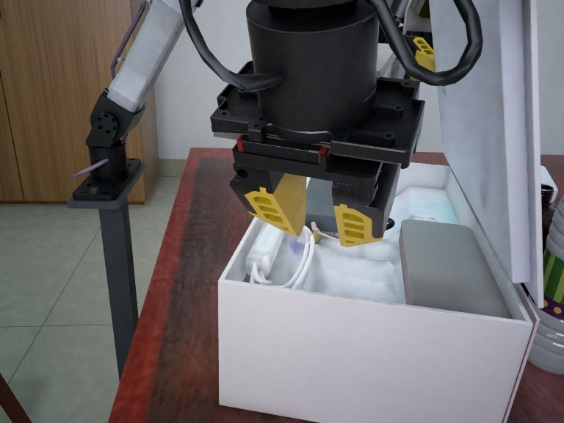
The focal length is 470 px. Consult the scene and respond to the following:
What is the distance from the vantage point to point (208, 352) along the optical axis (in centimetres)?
45.3

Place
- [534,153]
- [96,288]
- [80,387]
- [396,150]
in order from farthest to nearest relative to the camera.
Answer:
[96,288], [80,387], [534,153], [396,150]

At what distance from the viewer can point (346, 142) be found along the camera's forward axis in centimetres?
20.2

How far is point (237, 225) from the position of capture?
2.348ft

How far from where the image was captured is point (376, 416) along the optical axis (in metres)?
0.37

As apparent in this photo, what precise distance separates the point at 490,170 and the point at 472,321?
111 mm

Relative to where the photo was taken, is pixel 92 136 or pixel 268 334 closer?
pixel 268 334

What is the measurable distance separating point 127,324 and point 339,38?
0.90 meters

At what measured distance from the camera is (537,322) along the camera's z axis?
311 mm

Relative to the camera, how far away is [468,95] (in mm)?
392

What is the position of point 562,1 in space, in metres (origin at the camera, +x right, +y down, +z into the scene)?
(0.790, -0.592, 1.312)

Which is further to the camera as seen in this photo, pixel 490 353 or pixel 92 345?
pixel 92 345

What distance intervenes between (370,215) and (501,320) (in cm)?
15.2

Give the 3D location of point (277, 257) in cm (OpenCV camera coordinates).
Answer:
(-0.5, 4.5, 45.3)

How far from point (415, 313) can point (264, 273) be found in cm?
13.4

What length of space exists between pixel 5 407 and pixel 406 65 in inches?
52.82

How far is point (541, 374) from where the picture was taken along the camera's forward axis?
0.45 m

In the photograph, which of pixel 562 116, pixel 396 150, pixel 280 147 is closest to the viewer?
pixel 396 150

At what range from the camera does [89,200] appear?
2.483ft

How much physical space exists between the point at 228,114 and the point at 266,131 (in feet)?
0.07

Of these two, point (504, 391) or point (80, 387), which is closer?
point (504, 391)

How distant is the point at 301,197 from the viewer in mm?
291

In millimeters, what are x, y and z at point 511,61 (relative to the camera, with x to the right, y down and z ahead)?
(134, -88, 272)
